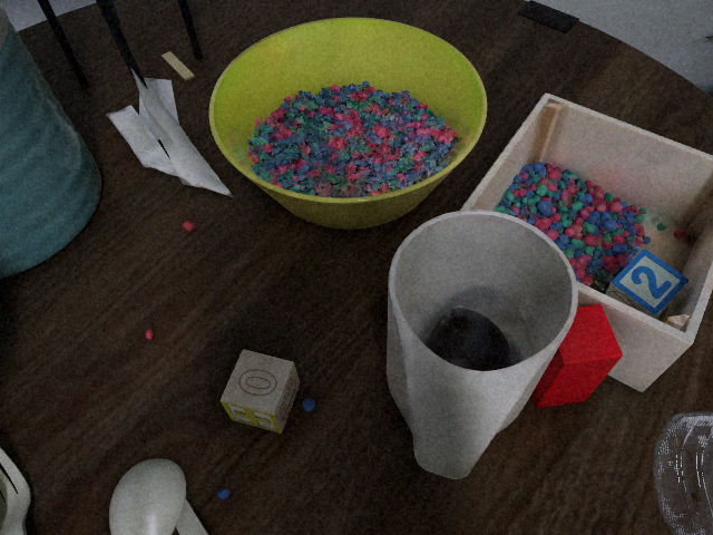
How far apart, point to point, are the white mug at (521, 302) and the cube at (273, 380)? about 13.4 centimeters
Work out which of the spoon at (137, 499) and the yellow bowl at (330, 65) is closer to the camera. the spoon
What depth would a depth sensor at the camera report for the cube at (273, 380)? about 29.3 centimeters
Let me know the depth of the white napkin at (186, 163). about 39.8 centimeters
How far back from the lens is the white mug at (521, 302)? about 28.9 centimeters
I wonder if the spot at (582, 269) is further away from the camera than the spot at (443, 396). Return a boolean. true
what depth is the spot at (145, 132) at about 43.2 centimeters
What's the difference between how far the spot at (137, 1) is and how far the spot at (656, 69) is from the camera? about 8.0 centimeters
